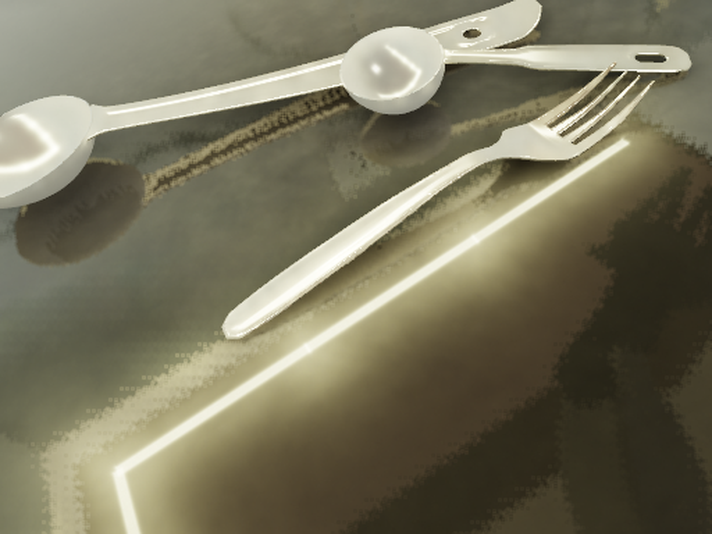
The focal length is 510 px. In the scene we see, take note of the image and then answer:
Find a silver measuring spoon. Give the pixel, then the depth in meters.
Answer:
(410, 71), 0.216 meters

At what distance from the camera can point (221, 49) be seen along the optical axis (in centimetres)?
28.0

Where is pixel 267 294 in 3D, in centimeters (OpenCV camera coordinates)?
(-2.9, 0.9, 16.7)

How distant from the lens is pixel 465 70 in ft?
0.720

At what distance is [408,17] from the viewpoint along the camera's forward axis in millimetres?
255

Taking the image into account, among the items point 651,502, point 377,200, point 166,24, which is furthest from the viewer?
point 166,24

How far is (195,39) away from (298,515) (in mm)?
266

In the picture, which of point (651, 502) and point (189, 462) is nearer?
point (651, 502)

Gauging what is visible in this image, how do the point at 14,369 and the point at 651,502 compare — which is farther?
the point at 14,369

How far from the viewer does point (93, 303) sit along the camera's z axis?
188 mm

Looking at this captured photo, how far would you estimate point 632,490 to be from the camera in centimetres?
11.5

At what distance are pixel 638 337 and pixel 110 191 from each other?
0.212 m

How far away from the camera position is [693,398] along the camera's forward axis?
12.3 cm

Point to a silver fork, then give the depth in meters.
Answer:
(367,231), 0.166 meters

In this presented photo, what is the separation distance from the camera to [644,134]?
0.176m

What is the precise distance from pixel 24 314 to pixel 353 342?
0.431 ft

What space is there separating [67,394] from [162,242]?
2.49 inches

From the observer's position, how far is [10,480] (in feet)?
0.502

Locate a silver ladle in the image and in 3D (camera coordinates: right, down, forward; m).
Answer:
[36,163], at (-0.154, -0.050, 0.246)

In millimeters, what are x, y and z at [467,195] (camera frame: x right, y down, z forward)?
(39, -25, 178)
